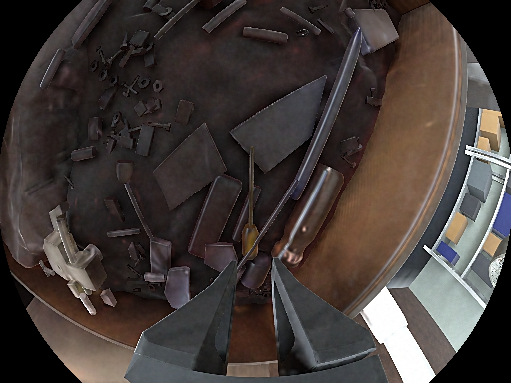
Query: Before grasping the pen seen at 334,98, what lateral and vertical alignment move is needed, in mm?
Result: Right 49 millimeters / up 103 millimeters
Query: How far are the pincers' tips from the small yellow screwdriver seen at 247,233, in mm?
Result: 24 millimeters
Query: Which one is less far from the gripper tips: the spot at pixel 263,321 or the spot at pixel 396,111?
Result: The spot at pixel 263,321
Query: The gripper should point straight at the spot at pixel 187,173. How far must it move in each in-plane direction, in mm?
Result: Left 44 millimeters / up 54 millimeters
Query: Distance the end effector must still advance to draw even with the pen seen at 334,98, in mm?
Result: 23 millimeters
